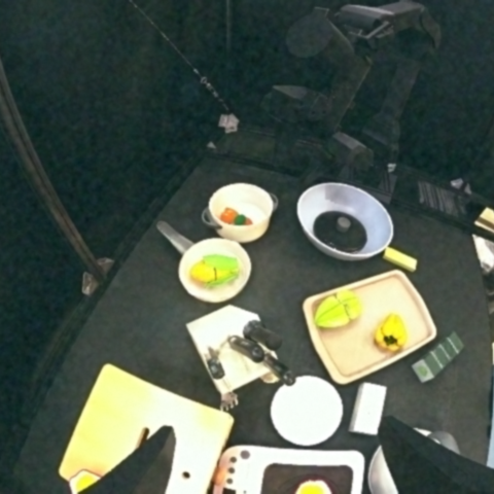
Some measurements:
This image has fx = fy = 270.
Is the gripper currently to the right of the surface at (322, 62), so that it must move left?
No.
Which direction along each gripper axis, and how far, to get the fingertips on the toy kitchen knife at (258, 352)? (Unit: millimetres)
The hand-frame displacement from the fingertips to the toy kitchen knife at (258, 352) is 5 mm left, 26 mm down and 117 mm forward.
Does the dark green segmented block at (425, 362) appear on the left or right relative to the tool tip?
It's right for the dark green segmented block at (425, 362).
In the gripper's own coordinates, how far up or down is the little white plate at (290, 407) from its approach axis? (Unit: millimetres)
In the gripper's own frame, the vertical correction needed to align with the little white plate at (290, 407) is 175 mm down.
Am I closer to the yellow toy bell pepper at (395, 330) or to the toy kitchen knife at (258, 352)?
The toy kitchen knife is nearer.
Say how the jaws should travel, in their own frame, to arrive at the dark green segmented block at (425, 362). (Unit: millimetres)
The TCP reaches the dark green segmented block at (425, 362) after a tool-frame translation of 253 mm right, 130 mm down and 216 mm forward.
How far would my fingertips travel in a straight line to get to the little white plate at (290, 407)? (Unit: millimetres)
About 278 mm from the little white plate.
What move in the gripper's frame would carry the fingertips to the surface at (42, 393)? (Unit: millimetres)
Using the gripper's own axes, the move from the fingertips to the surface at (42, 393) is 338 mm left, 184 mm down and 185 mm forward.
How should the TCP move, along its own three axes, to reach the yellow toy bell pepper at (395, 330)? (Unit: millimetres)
Measured from the fingertips in the gripper's frame, the yellow toy bell pepper at (395, 330) lies 204 mm right, 84 mm down and 247 mm forward.
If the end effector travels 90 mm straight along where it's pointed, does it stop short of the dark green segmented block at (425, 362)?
Yes.
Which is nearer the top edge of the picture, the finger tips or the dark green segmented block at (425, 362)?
The dark green segmented block at (425, 362) is closer to the top edge than the finger tips.
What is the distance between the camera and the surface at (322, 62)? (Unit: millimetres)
It's 239 mm away.
